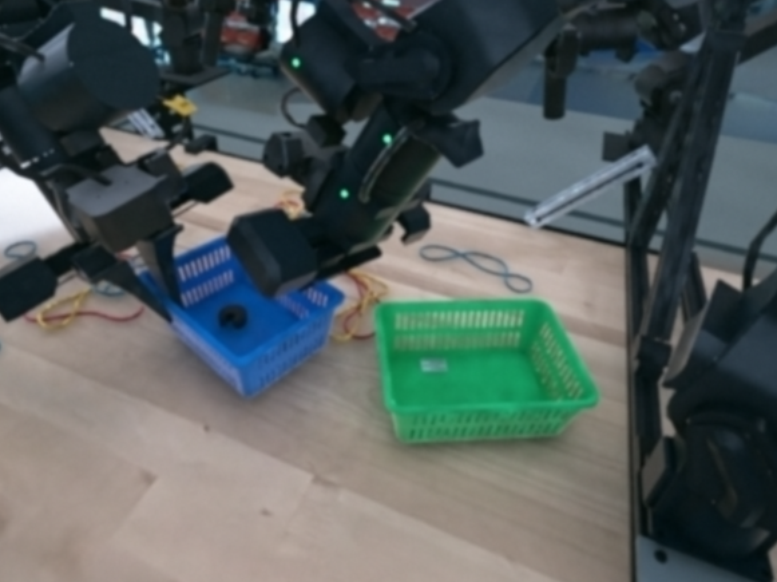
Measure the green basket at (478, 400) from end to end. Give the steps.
Real size ≈ 15.6 cm
Opposite edges: (381, 372), (583, 363)
Size in the image = √((583 - 381)² + (372 - 363)²) = 202 px
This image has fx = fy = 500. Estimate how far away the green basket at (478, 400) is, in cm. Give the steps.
Depth = focal length · real size / size in the image = 500 · 15.6 / 202 = 38.6 cm
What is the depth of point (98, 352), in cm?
45.5
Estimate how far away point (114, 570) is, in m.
0.310
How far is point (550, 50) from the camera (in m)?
0.670
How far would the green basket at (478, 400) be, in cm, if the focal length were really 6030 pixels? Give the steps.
Depth = focal length · real size / size in the image = 6030 · 15.6 / 202 = 465.7 cm
